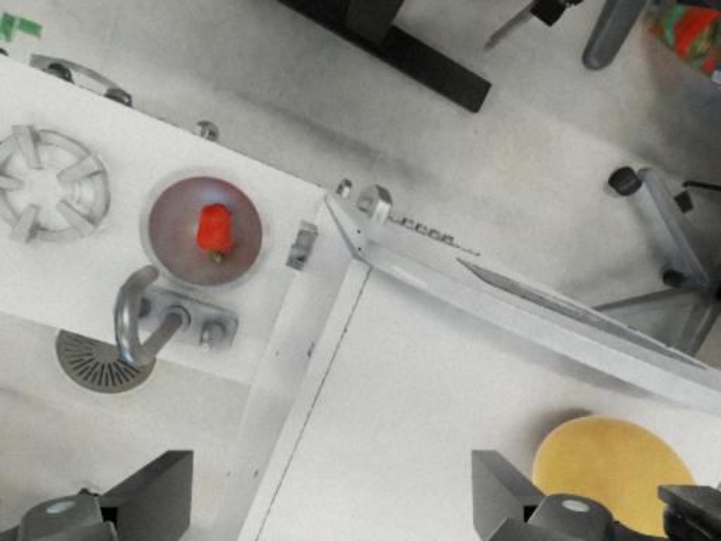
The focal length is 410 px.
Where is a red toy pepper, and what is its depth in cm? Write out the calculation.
Position in the image: (220, 230)
Edge pixels: (214, 202), (214, 257)
Apparent size = 257 - 202 = 55 px
True size ~ 7.6 cm
Depth = focal length * true size / apparent size = 410 * 7.6 / 55 = 56.7 cm
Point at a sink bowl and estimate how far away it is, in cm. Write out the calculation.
Position in the image: (172, 216)
Edge pixels: (139, 229), (271, 229)
Apparent size = 271 - 139 = 132 px
True size ~ 16.5 cm
Depth = focal length * true size / apparent size = 410 * 16.5 / 132 = 51.2 cm
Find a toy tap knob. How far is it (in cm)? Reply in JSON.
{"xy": [206, 337], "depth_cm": 50.5}
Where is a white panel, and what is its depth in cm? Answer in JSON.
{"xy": [665, 369], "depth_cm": 14.5}
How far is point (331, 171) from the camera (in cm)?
96.4
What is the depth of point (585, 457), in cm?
16.9
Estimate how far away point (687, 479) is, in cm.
16.2
